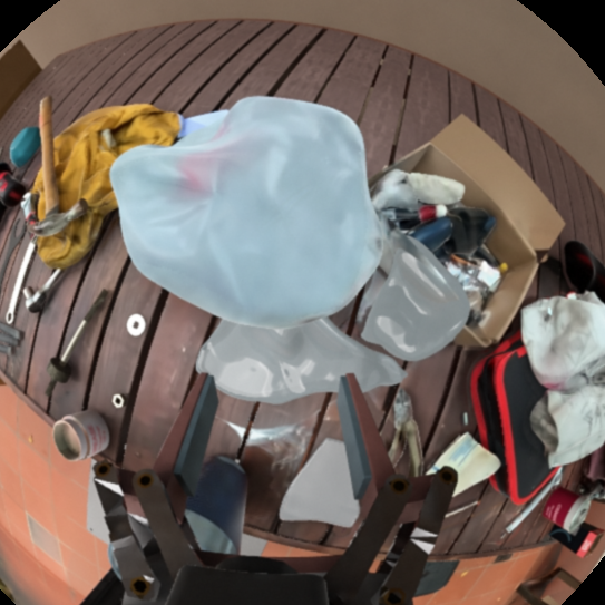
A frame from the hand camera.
What is the true 3D distance from the white rag at column 558, row 345 to the hammer at column 48, row 158? Use cm. A rough figure will do. 68 centimeters
What is the true 3D distance from the spot at pixel column 265, row 583 to the large translucent plastic bag at column 271, row 194? Use cm. A rough figure will do. 15 centimeters
What is the true 3D distance from the pliers at column 401, row 402 to the spot at pixel column 199, row 56? Use cm. A rough figure will do. 70 centimeters
What is the true 3D distance from the spot at pixel column 133, row 315 to the spot at pixel column 135, row 181? Use cm. A rough figure will do. 19 centimeters
What is the true 3D distance from the spot at pixel column 444, row 214 to the spot at pixel column 530, row 340? Use cm. A rough figure will do. 17 centimeters
Tell me: the hammer at column 48, row 158 or the large translucent plastic bag at column 271, row 194, which is nearer the camera? the large translucent plastic bag
Tell me how far into the scene the white rag at column 558, row 345 sits, measured from the camera. Use cm. A rough figure will do. 21 centimeters
